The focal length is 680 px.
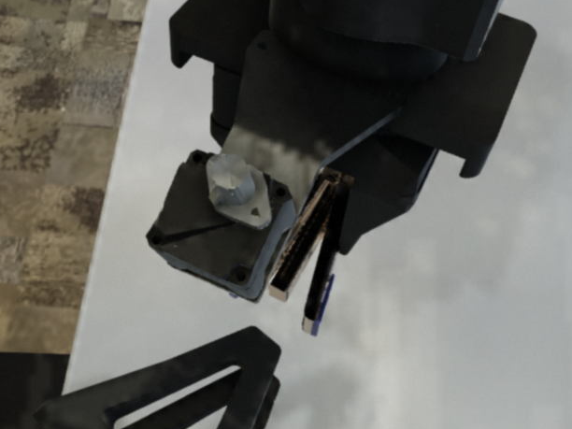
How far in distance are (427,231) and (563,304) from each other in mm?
99

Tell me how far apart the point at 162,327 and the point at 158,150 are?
0.133 metres

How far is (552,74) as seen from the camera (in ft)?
1.744

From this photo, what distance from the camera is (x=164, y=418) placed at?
0.268 meters

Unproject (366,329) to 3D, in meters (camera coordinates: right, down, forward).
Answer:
(0.051, 0.073, 0.421)

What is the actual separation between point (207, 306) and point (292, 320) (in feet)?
0.177

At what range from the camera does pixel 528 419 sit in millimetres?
395

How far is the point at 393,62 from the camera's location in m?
0.192

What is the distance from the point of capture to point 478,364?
411 millimetres

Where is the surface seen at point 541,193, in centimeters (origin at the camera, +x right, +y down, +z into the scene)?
(17.9, -1.4, 47.6)

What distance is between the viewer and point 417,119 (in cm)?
19.2

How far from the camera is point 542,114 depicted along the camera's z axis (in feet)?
1.678

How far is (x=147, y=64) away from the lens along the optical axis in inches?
20.63

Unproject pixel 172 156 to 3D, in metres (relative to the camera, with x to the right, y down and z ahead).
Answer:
(-0.079, -0.039, 0.483)

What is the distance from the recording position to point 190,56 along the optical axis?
219mm
